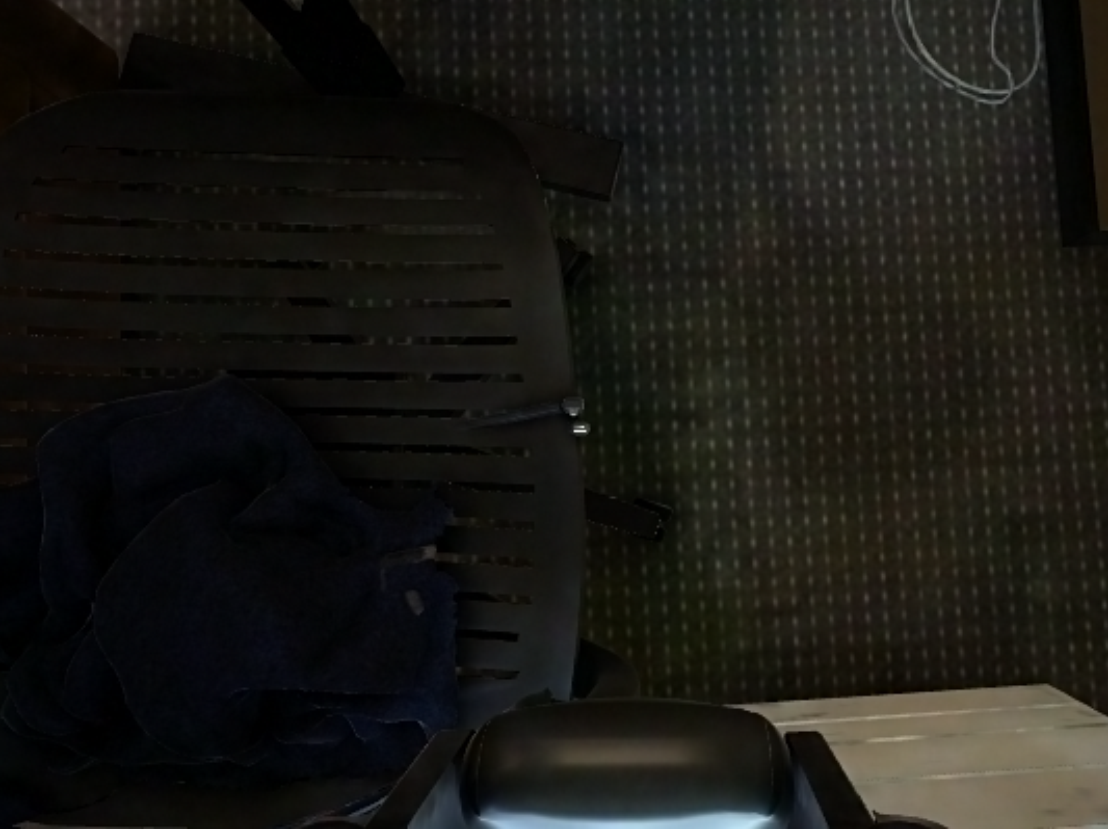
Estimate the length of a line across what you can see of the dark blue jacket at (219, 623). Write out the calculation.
Real size ≈ 26.7 cm
Edges: (189, 388), (241, 787)
Apparent size = √((241 - 189)² + (787 - 388)²) = 402 px
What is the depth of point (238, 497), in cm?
46.6
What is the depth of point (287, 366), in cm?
51.8
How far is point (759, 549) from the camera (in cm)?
91.6
